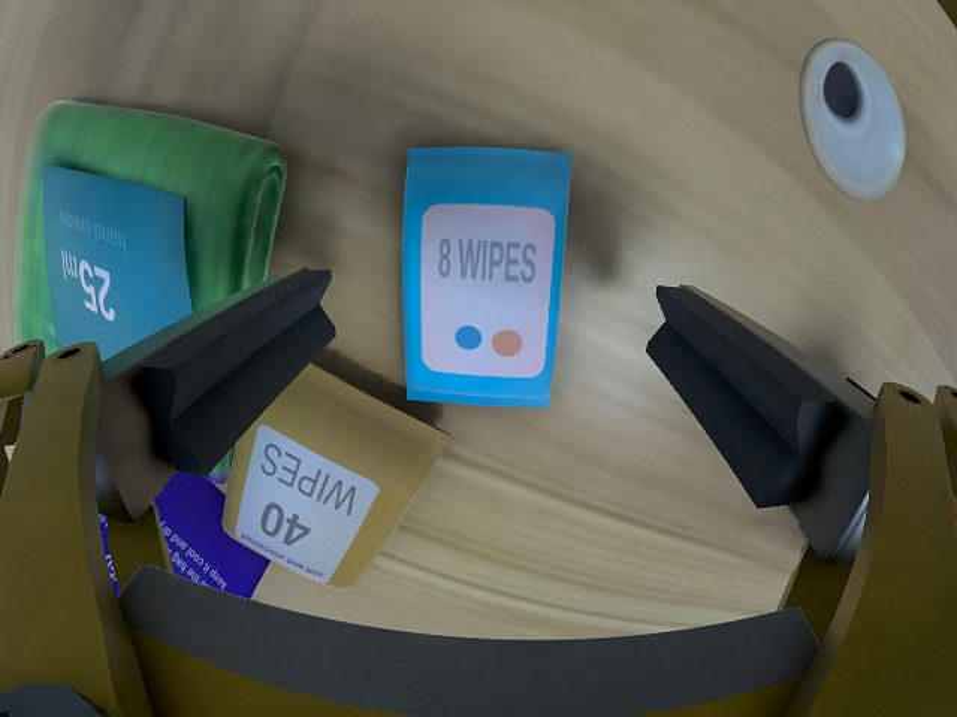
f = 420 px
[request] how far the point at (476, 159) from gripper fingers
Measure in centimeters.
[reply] 4.4 centimetres.
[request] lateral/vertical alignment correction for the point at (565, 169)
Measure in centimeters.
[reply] Right: 2.3 centimetres, then up: 3.9 centimetres.
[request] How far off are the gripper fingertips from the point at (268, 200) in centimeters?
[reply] 8.7 centimetres.
